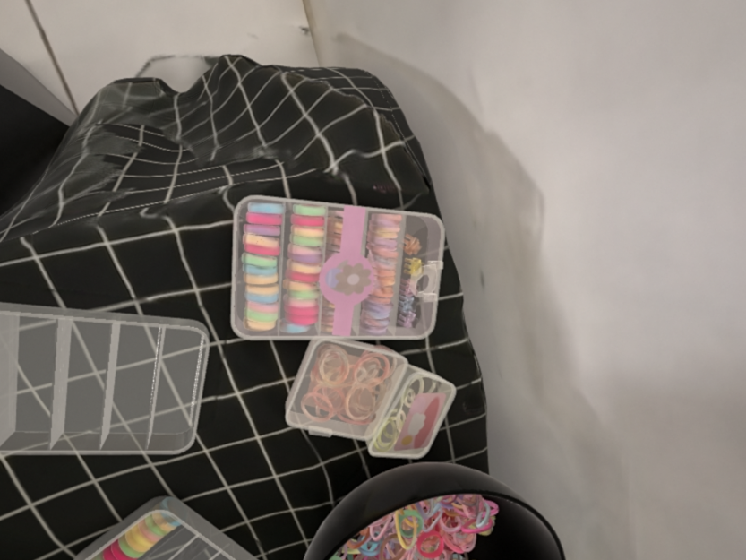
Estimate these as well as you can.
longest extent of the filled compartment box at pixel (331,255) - 12.2 centimeters
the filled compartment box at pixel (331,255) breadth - 7.8 centimeters
